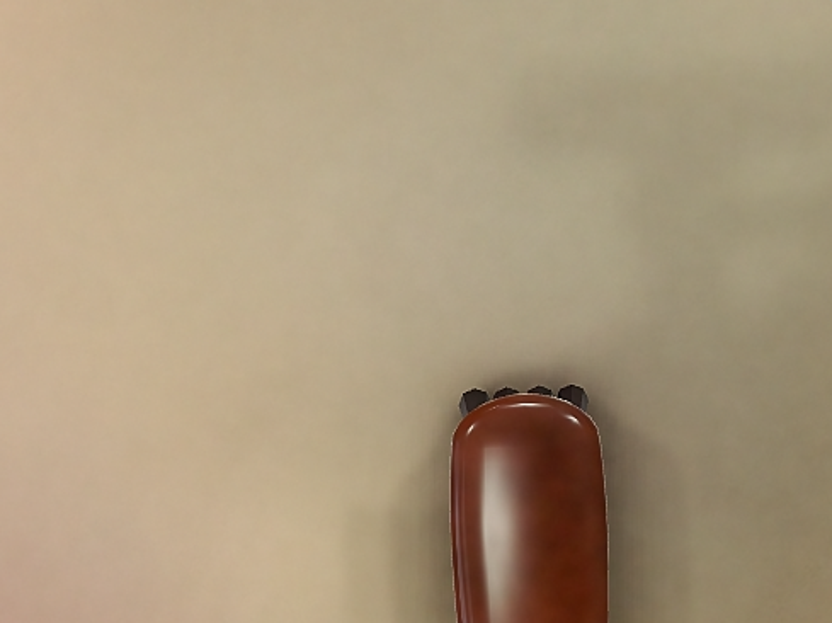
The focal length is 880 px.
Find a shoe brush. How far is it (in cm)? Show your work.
Location: (506, 467)
Edges: (451, 545), (608, 541)
Span in pixels = √((608 − 451)² + (545 − 541)²) = 157 px
Actual span ≈ 3.4 cm
Distance from the camera = focal length × actual span / span in pixels = 880 × 3.4 / 157 = 19.1 cm
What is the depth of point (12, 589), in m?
0.217
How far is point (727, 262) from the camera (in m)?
0.221
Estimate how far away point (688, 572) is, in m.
0.220
